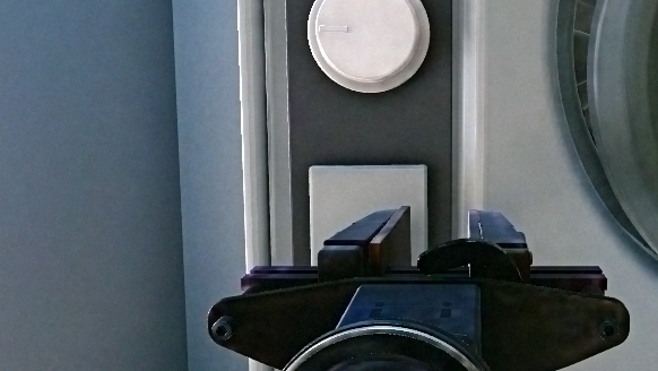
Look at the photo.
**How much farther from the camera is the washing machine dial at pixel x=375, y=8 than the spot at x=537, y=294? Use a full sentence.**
Seen from the camera, the washing machine dial at pixel x=375, y=8 lies further off than the spot at x=537, y=294 by about 8.7 centimetres.

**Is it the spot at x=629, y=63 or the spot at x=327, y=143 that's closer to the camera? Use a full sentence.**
Of the spot at x=629, y=63 and the spot at x=327, y=143, nearest the camera position is the spot at x=629, y=63.

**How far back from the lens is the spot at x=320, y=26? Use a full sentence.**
In this image, the depth of the spot at x=320, y=26 is roughly 21.6 centimetres.

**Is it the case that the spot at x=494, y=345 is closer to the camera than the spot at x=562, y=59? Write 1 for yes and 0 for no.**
1

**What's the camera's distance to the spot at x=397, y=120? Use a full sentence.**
The distance from the camera to the spot at x=397, y=120 is 23.8 centimetres.

